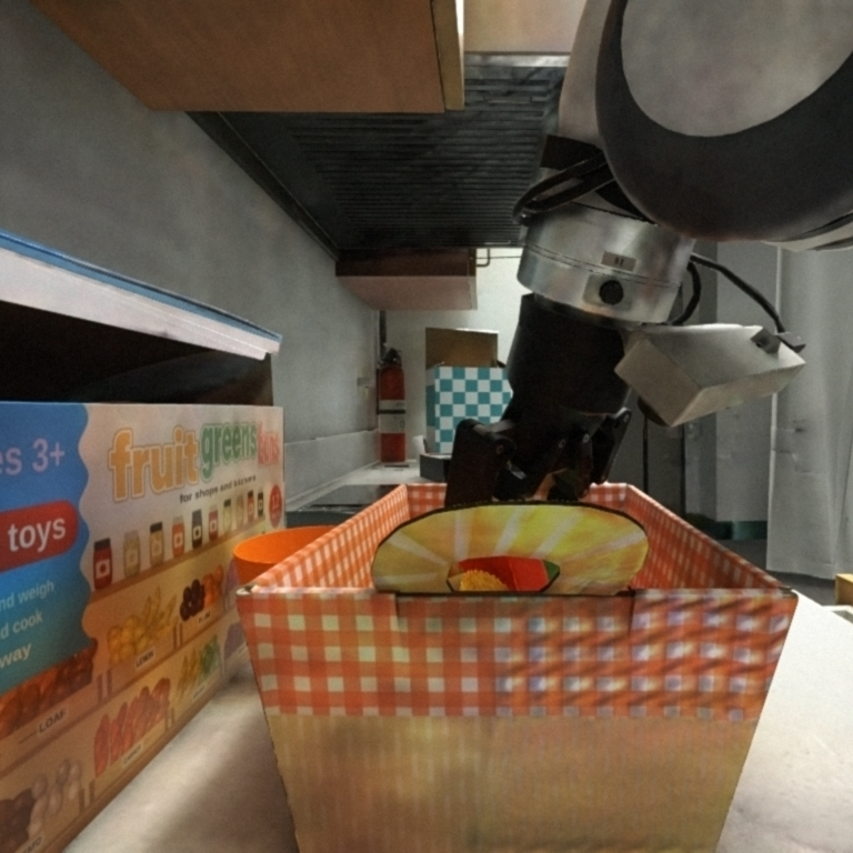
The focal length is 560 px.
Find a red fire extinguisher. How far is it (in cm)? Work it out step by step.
Pixel: (392, 417)
Edges: (391, 345), (391, 461)
Apparent size = 461 - 345 = 116 px
Actual size ≈ 37.0 cm
Distance = focal length · actual size / apparent size = 560 · 37.0 / 116 = 178.6 cm
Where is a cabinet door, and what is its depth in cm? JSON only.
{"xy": [454, 28], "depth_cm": 49.6}
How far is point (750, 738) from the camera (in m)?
0.18
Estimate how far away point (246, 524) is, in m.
0.35
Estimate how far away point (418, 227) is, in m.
1.22
